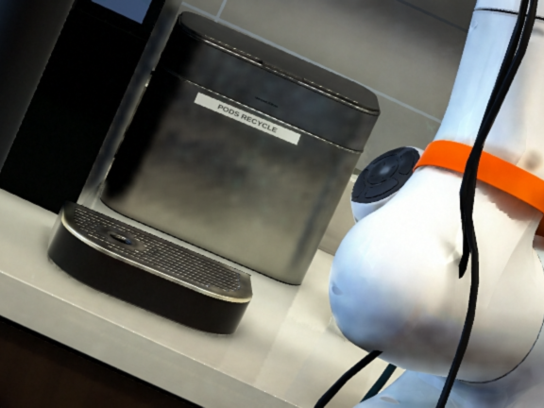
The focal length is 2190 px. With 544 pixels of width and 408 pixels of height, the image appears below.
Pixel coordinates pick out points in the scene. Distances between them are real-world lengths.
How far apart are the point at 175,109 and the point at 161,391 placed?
40.6 centimetres

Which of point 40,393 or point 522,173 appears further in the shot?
point 40,393

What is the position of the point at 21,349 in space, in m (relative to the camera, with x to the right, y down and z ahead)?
(-0.235, 0.137, 2.047)

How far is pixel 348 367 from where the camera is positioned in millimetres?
2208

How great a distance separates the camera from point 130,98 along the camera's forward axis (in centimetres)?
234.6

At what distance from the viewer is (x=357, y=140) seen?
2366 millimetres

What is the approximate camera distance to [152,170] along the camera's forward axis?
2361 millimetres

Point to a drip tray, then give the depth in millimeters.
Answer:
(133,258), 2086 millimeters

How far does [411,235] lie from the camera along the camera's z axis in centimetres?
141.5

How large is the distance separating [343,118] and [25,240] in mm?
403

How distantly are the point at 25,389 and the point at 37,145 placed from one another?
309 millimetres

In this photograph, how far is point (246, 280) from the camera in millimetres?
2185

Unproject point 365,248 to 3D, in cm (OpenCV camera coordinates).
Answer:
(6.1, 2.9, 142.4)

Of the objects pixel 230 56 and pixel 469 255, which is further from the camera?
pixel 230 56

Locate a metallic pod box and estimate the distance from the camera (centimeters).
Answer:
[248,106], 234.5 centimeters

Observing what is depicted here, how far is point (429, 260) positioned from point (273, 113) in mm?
957

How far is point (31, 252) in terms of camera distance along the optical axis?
2.113 metres

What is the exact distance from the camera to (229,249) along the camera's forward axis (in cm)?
238.6
